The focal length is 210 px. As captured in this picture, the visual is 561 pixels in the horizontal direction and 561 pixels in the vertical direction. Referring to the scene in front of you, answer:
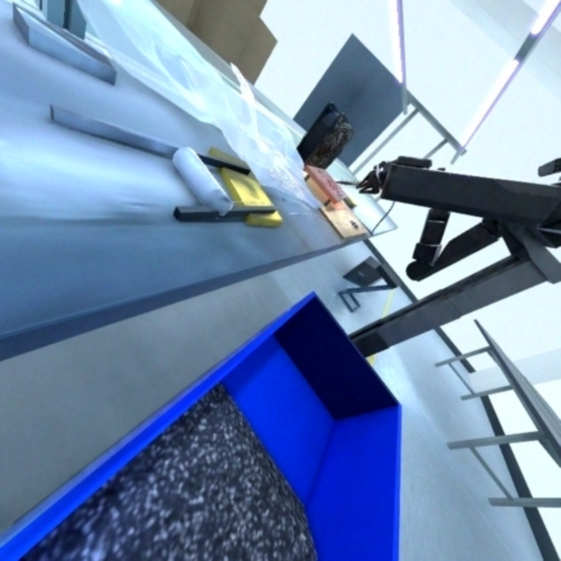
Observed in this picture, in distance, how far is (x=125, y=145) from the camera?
0.812ft

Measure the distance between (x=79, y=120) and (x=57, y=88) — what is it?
0.227ft

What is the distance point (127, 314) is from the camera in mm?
169

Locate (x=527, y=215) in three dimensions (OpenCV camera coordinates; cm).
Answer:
(53.8, -14.2, 46.3)

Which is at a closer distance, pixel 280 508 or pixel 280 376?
pixel 280 508

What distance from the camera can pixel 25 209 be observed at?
14.5 cm

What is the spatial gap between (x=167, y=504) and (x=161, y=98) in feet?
2.109

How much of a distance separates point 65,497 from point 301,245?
40.7cm

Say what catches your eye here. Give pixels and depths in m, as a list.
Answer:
- red perforated board [321,176]: 0.729 m
- blue bin [280,393]: 0.624 m
- elongated metallic block [62,40]: 0.250 m
- black fan [328,145]: 0.762 m
- clear plastic bag [266,135]: 0.381 m

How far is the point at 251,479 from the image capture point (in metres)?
0.380

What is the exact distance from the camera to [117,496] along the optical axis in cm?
27.2

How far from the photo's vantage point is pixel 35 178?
0.160 meters

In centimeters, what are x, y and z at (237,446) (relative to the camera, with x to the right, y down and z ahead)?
(-7.9, 30.9, 39.5)

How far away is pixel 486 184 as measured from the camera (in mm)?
469

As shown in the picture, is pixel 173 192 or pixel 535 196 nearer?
pixel 173 192

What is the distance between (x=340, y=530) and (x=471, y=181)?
2.524 ft

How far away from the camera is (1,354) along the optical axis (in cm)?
11.7

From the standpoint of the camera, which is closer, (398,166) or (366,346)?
(398,166)
